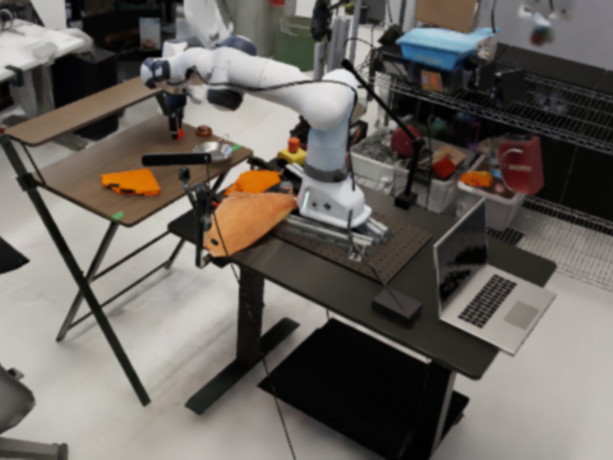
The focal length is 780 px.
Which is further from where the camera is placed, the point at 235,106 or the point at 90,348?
the point at 90,348

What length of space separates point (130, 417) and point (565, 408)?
1.55 meters

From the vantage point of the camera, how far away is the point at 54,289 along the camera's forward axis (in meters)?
3.17

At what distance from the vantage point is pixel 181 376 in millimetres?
2815

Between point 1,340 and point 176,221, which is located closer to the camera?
point 176,221

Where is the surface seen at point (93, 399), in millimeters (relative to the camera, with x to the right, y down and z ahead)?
(-732, 583, 2693)

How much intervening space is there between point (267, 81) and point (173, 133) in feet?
2.47

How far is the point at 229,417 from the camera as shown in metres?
2.67

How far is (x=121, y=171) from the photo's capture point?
2.60 m

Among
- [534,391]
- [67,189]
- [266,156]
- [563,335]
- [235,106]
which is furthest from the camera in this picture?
[266,156]

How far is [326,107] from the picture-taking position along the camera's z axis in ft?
6.60

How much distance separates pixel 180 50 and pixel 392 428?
1.40 metres

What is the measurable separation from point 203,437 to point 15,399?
2.302ft

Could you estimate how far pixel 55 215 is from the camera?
3613mm

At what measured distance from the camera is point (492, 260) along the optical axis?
226.0cm

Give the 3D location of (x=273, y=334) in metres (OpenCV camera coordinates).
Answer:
(-0.124, 0.397, 2.968)

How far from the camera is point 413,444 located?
2.47 meters
